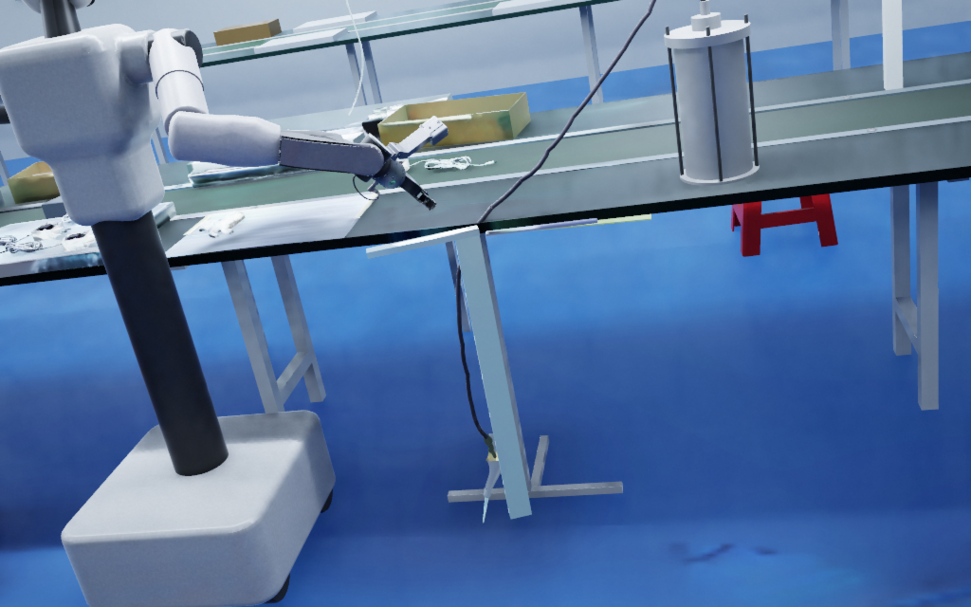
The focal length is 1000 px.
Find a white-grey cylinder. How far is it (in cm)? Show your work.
Position in the image: (728, 162)
Edges: (672, 95), (752, 90)
Size in the image = √((752 - 672)² + (95 - 90)²) = 80 px
Physical size ≈ 16.6 cm
Distance from the camera = focal length · physical size / size in the image = 1000 · 16.6 / 80 = 207.5 cm
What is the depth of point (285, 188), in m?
2.774
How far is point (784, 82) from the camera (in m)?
2.865
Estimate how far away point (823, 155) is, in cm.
219.2
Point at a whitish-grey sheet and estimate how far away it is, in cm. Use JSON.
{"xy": [274, 218], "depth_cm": 249.1}
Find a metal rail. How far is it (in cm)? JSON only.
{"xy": [944, 120], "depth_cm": 225.8}
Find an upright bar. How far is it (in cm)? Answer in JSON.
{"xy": [495, 385], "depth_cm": 228.9}
